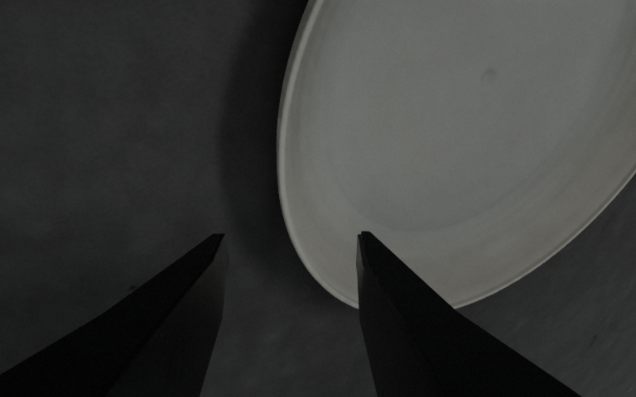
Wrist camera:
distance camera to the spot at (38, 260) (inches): 6.4
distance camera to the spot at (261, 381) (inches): 9.9
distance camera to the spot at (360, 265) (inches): 4.4
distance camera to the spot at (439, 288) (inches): 9.5
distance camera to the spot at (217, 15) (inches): 5.9
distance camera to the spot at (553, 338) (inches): 15.5
